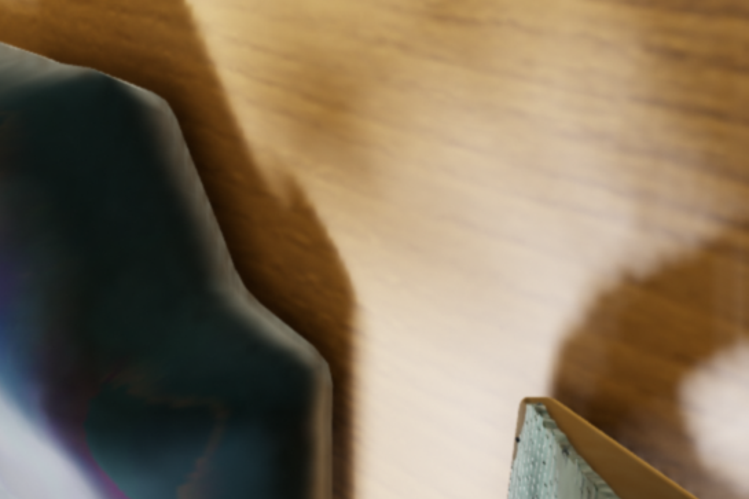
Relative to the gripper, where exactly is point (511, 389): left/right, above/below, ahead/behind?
1 inch right, 0 inches up, 0 inches forward
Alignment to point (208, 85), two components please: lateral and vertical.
0 inches left, 1 inch up
